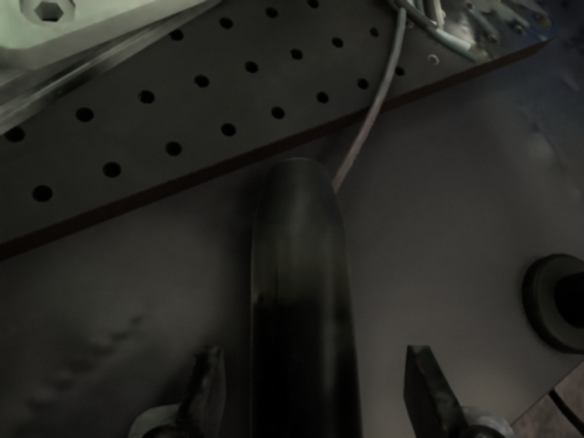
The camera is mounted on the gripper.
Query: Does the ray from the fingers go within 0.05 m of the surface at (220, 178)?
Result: No
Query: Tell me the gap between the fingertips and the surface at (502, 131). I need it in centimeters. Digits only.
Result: 19.1
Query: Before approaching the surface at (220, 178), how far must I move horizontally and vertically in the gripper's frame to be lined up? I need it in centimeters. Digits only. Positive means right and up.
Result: [-3.9, 4.9]
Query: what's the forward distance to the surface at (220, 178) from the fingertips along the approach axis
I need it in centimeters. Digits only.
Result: 6.7
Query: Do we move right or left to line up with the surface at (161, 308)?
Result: left
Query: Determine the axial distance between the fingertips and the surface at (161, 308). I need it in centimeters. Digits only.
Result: 2.6
